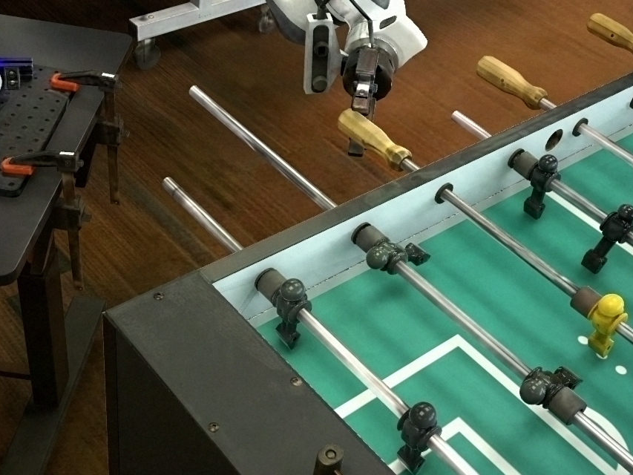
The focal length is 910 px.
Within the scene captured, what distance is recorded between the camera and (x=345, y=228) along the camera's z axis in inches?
43.26

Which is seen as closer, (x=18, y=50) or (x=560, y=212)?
(x=560, y=212)

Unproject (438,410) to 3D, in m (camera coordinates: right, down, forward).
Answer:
(0.137, 0.195, 1.030)

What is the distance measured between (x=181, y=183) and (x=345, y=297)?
1.38 m

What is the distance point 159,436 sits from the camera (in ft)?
3.06

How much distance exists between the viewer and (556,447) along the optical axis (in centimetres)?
101.3

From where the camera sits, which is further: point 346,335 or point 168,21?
point 168,21

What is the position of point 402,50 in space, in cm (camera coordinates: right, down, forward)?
(13.0, -28.2, 138.3)

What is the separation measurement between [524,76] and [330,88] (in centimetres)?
69.8

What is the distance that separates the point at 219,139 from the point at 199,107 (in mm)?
169

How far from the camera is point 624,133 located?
1.50 meters

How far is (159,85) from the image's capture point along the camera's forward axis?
9.114ft

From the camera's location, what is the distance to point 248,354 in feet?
2.98

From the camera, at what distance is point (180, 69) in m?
2.86

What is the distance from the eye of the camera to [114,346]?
3.070 feet

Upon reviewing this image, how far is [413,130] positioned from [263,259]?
1820mm

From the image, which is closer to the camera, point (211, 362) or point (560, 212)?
point (211, 362)
